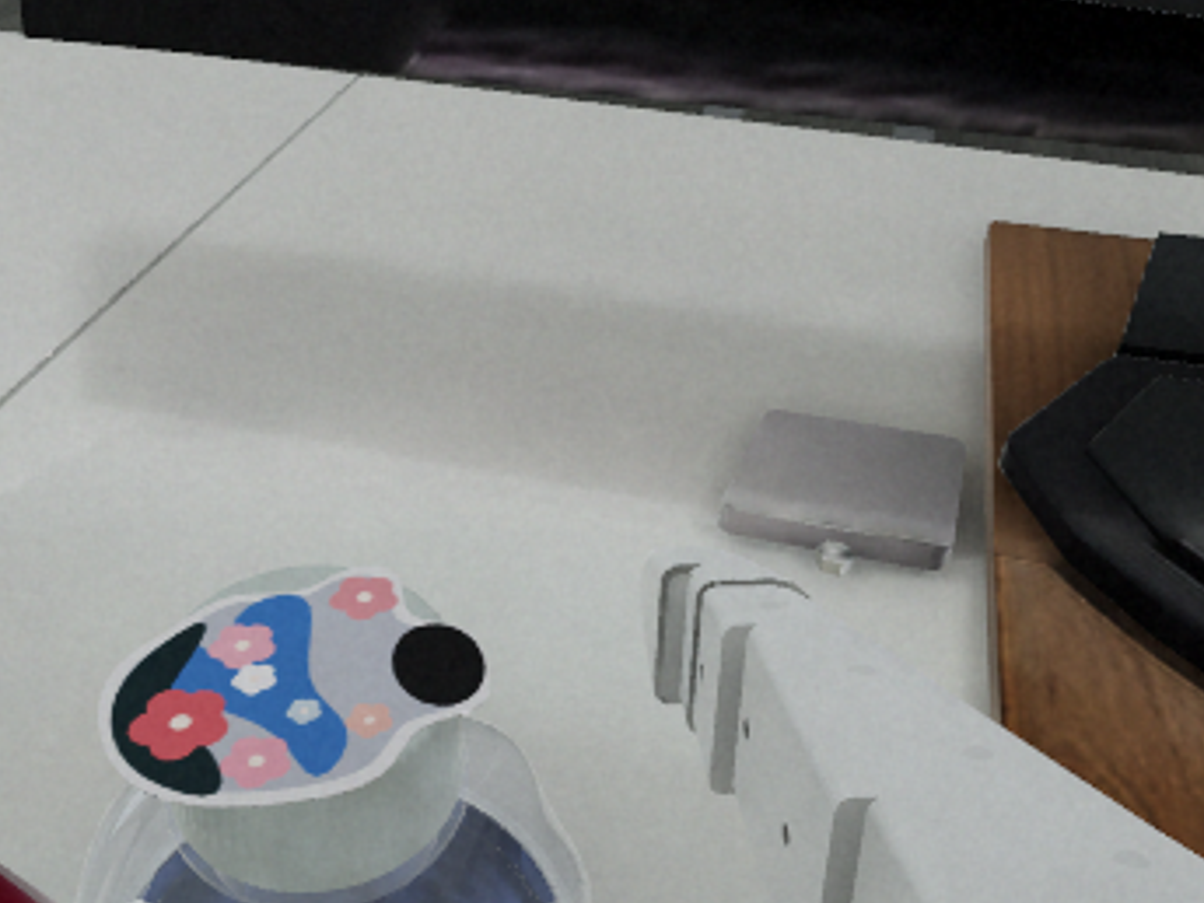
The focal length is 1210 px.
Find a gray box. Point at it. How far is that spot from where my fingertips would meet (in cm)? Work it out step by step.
Where the fingertips would meet: pixel (474, 584), depth ~ 10.2 cm
Gray box: pixel (901, 523), depth ~ 30.1 cm
Ahead = object depth - fingertip depth = 30.1 - 10.2 = 19.9 cm
Right of the fingertips ~ 11.2 cm
Down from the fingertips ~ -0.3 cm
Total distance = sqrt(ahead**2 + right**2 + down**2) = sqrt(19.9**2 + 11.2**2 + (-0.3)**2) = 22.8 cm
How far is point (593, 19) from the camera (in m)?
0.250
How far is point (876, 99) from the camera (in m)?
0.241
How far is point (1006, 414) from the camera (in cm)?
33.7
